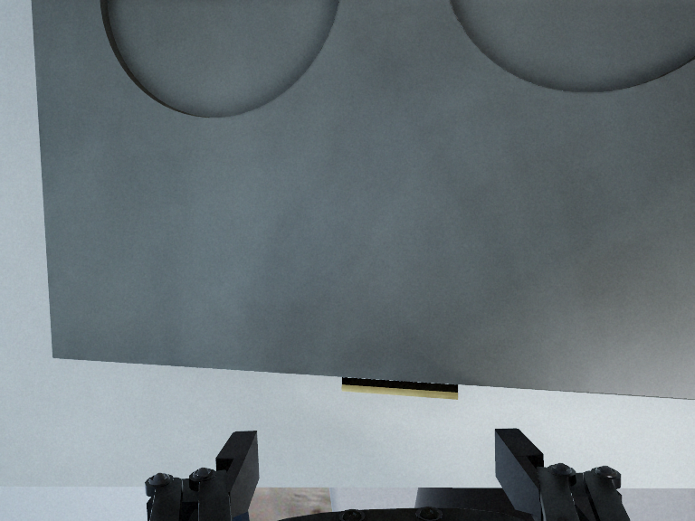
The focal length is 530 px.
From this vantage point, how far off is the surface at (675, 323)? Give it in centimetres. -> 13.9 centimetres.
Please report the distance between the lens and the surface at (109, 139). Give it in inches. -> 6.7 inches.
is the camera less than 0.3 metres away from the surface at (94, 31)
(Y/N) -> Y.
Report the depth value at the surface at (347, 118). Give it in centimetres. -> 15.3 centimetres.
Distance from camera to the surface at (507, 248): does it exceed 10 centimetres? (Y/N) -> Y.
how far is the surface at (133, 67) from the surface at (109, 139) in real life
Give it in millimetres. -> 24 millimetres.
